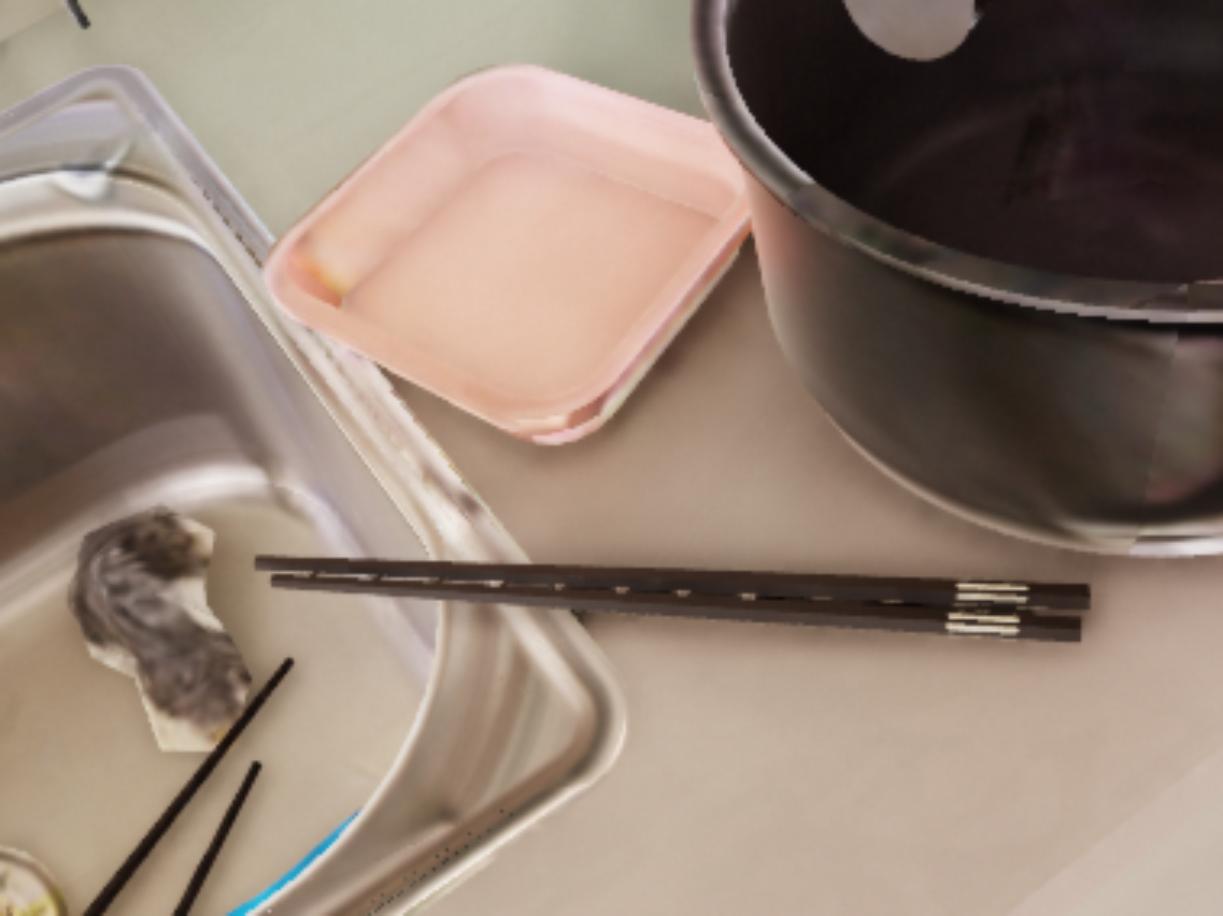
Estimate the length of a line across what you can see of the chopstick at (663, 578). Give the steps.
Physical span ≈ 24.0 cm
Edges: (255, 561), (1090, 597)
Apparent span = sqrt((1090 - 255)^2 + (597 - 561)^2) = 836 px
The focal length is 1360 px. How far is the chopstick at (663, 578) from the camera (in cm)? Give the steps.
Depth = focal length * physical span / apparent span = 1360 * 24.0 / 836 = 39.0 cm
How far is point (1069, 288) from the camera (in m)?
0.273
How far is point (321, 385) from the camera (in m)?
0.467
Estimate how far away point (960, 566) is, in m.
0.378
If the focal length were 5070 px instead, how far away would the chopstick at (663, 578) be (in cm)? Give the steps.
Depth = focal length * physical span / apparent span = 5070 * 24.0 / 836 = 145.6 cm
